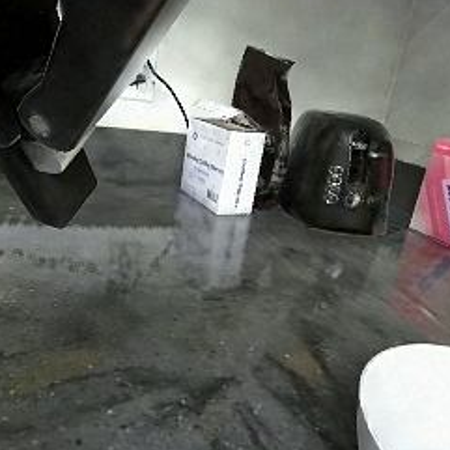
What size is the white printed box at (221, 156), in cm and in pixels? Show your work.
Actual size ≈ 17.6 cm
Opposite edges: (210, 208), (232, 106)
Apparent size = √((232 − 210)² + (208 − 106)²) = 104 px
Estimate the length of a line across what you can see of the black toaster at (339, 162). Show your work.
Actual size ≈ 20.8 cm
Opposite edges: (330, 231), (346, 112)
Apparent size = √((346 − 330)² + (231 − 112)²) = 120 px
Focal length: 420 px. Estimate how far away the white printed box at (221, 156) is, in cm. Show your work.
Depth = focal length × actual size / apparent size = 420 × 17.6 / 104 = 71.1 cm
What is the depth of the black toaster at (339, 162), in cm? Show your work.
Depth = focal length × actual size / apparent size = 420 × 20.8 / 120 = 72.8 cm
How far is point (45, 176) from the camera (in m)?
0.118
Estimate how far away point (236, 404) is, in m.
0.304
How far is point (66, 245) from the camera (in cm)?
51.5
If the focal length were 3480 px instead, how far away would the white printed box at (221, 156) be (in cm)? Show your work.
Depth = focal length × actual size / apparent size = 3480 × 17.6 / 104 = 588.9 cm
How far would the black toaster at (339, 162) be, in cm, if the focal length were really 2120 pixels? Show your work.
Depth = focal length × actual size / apparent size = 2120 × 20.8 / 120 = 367.5 cm
